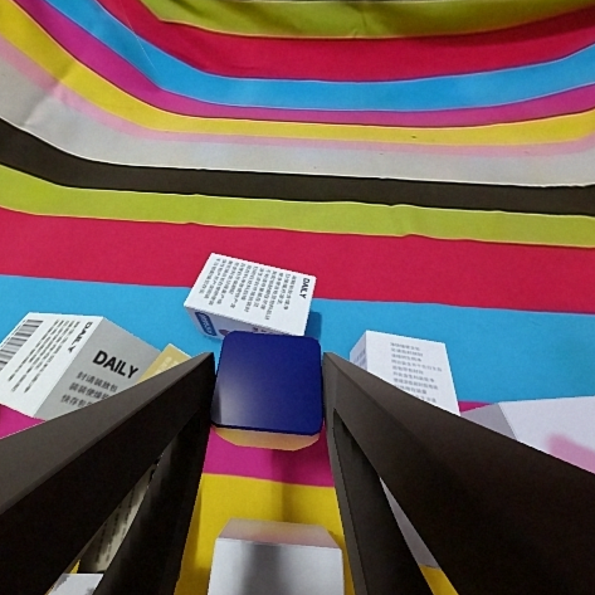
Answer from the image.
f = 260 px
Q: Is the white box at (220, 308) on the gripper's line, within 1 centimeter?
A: no
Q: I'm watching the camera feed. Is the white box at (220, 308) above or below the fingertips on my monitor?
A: The white box at (220, 308) appears above the fingertips in the picture.
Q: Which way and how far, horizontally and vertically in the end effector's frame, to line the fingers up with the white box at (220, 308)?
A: It's 2.8 centimeters left and 1.1 centimeters down.
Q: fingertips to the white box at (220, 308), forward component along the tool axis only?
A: That'd be 6.9 centimeters.
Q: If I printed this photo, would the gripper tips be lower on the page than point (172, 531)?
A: No.
